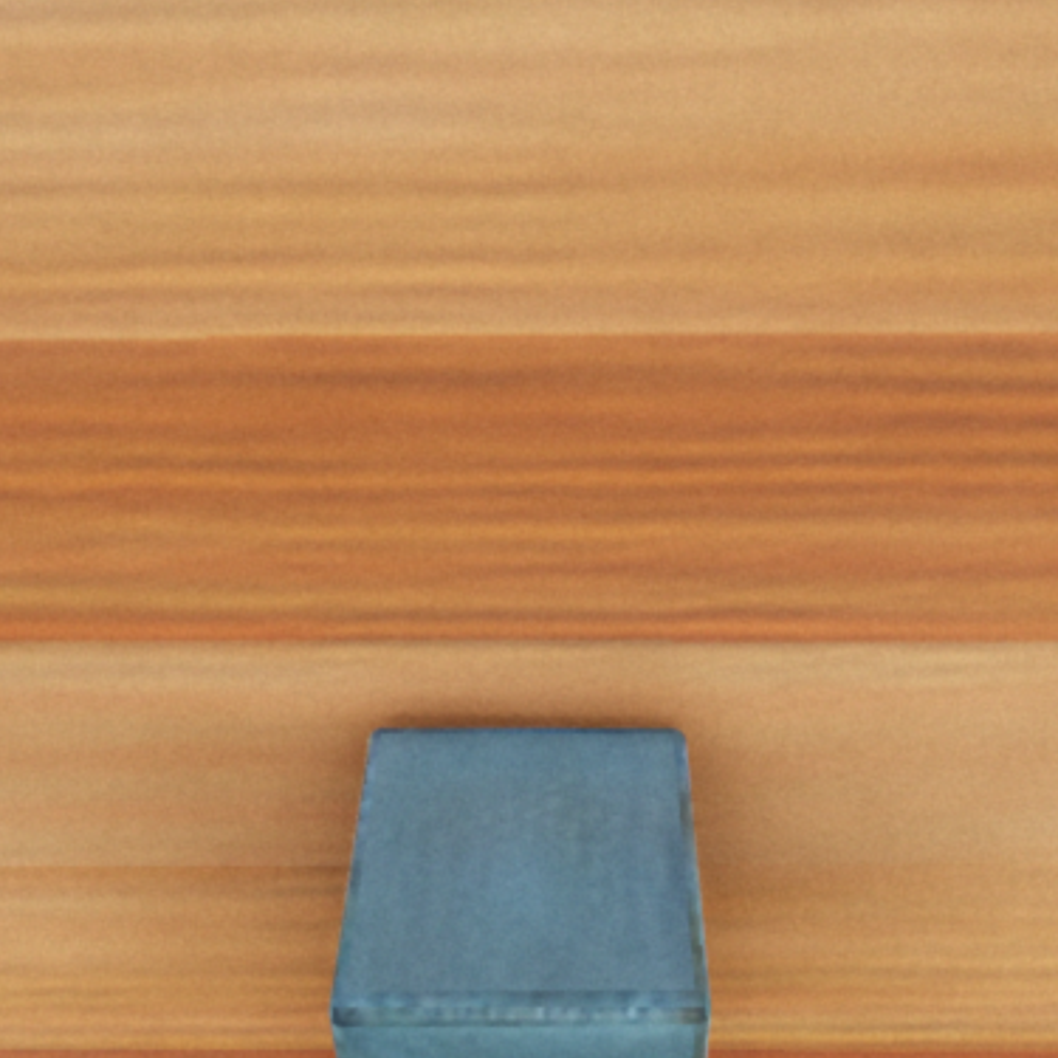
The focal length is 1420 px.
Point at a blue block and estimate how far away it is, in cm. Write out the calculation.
Pixel: (588, 1028)
Endpoints: (330, 998), (710, 998)
Span in the image = 710 − 330 = 380 px
Real span ≈ 2.8 cm
Distance from the camera = focal length × real span / span in the image = 1420 × 2.8 / 380 = 10.5 cm
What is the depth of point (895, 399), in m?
0.108
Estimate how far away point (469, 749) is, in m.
0.125
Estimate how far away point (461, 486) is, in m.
0.113
